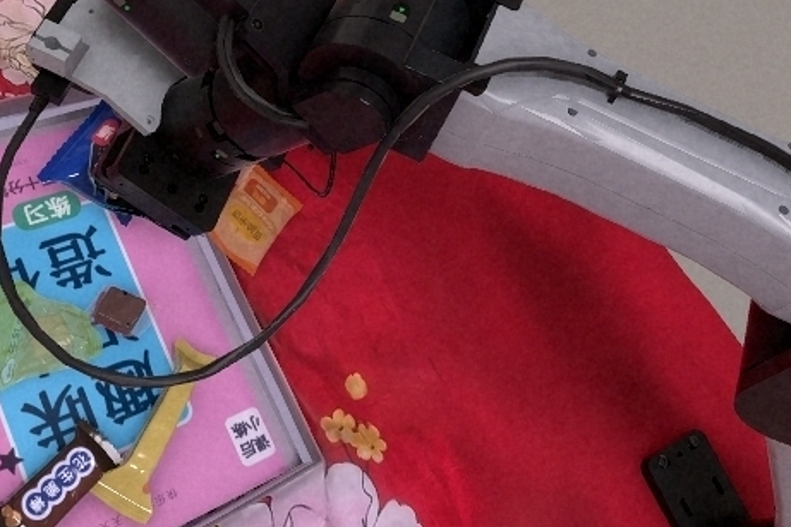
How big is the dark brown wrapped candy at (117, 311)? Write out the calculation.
Actual span ≈ 4.2 cm
Edges: (92, 300), (150, 325)
Apparent span = √((150 - 92)² + (325 - 300)²) = 63 px
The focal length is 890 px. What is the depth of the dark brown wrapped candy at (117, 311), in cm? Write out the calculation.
Distance = focal length · actual span / apparent span = 890 · 4.2 / 63 = 59.3 cm
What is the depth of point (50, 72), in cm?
46.4
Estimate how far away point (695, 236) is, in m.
0.37
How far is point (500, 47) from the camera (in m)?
0.36
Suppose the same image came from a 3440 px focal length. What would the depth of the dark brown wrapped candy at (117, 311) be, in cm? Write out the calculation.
Distance = focal length · actual span / apparent span = 3440 · 4.2 / 63 = 229.3 cm
